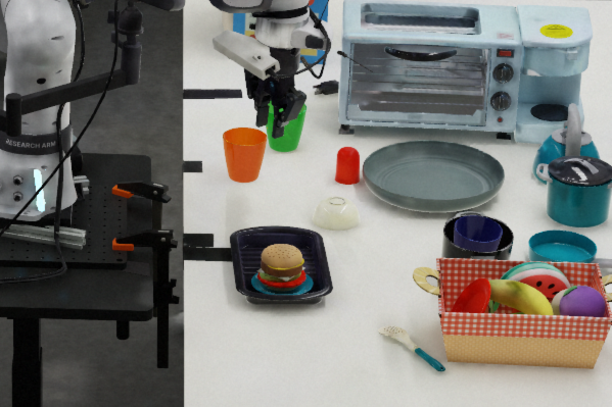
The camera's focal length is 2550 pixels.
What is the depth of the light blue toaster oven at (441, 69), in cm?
483.5
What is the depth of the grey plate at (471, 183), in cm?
445.4
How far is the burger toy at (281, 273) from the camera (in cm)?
406.9
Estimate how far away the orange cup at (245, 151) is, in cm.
468.3
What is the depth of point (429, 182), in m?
4.48
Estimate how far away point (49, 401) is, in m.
5.31
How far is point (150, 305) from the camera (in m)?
4.11
